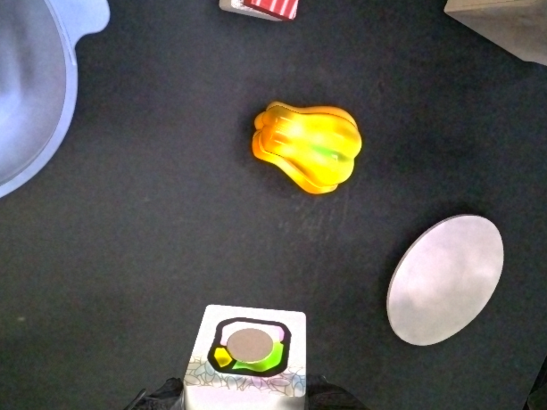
Looking at the white round plate seen at (433,269) and the spot at pixel (198,5), the one further back is the white round plate seen at (433,269).
Looking at the spot at pixel (434,398) and the spot at pixel (155,322), the one further back is the spot at pixel (434,398).
Looking at the spot at pixel (375,374) and the spot at pixel (165,214), the one further back is the spot at pixel (375,374).
The spot at pixel (102,326) sits 0.27 m from the camera.
The spot at pixel (237,266) is at a depth of 0.30 m.
The vector from the spot at pixel (102,326) to the white round plate seen at (433,269) has a length of 0.27 m.
